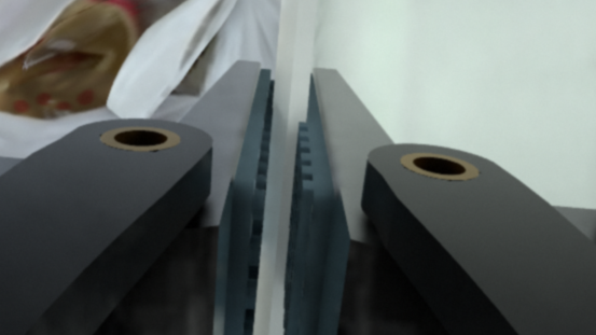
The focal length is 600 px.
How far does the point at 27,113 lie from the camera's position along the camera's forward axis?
0.193 meters

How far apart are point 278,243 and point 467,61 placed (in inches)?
3.48

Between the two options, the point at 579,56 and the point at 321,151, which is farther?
the point at 579,56

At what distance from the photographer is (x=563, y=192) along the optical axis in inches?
5.71

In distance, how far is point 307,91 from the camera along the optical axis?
0.264 feet

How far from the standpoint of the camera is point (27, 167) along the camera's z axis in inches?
1.49

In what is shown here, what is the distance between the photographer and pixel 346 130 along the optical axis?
0.240ft

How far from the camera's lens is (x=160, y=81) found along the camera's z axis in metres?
0.194

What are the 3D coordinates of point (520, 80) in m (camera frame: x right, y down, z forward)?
(0.054, -0.021, 0.146)

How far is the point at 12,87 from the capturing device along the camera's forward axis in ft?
0.633

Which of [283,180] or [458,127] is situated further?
[458,127]

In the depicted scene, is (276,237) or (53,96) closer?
(276,237)

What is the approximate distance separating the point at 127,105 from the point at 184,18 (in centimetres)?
3.6

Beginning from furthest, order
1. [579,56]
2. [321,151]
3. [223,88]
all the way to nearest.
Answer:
[579,56] → [223,88] → [321,151]

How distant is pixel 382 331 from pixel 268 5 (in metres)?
0.185

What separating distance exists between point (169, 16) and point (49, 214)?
180 millimetres

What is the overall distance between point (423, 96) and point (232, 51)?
0.283 ft

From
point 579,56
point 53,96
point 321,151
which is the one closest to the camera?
point 321,151

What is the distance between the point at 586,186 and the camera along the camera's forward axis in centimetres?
14.4

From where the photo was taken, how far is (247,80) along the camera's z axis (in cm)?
9.6

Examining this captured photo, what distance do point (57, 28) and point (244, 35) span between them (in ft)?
0.209

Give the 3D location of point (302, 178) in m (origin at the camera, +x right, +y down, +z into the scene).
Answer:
(0.000, 0.001, 0.061)

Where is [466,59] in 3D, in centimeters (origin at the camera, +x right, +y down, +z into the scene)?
(4.1, -2.7, 14.8)
